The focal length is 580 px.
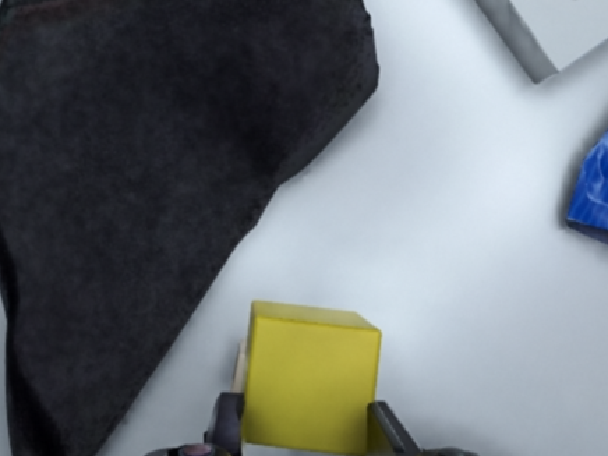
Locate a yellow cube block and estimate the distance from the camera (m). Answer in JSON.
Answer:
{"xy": [304, 375], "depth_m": 0.135}

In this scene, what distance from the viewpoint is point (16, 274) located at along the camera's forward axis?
25.7 cm

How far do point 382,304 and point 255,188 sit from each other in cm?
7.8

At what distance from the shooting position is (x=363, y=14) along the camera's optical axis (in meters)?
0.235

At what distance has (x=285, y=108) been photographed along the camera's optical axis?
24.6cm

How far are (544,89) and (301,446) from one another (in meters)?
0.210

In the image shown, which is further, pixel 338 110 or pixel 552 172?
pixel 552 172

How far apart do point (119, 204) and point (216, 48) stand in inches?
3.15

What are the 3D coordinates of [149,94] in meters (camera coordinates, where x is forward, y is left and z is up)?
(0.246, 0.067, 0.058)

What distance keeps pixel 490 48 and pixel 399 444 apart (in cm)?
21.3

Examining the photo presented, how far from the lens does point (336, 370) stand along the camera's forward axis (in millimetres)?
135

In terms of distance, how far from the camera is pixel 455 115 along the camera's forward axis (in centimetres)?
27.1

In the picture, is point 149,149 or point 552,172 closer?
point 149,149

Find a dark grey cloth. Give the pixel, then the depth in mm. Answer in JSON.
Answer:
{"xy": [149, 35], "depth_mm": 246}

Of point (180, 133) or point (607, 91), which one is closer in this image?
point (180, 133)

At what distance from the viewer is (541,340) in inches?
10.82

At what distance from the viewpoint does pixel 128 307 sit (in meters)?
0.251

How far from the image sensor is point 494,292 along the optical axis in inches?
10.76

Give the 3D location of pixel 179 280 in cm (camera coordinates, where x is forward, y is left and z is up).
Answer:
(25.7, 5.6, -2.3)
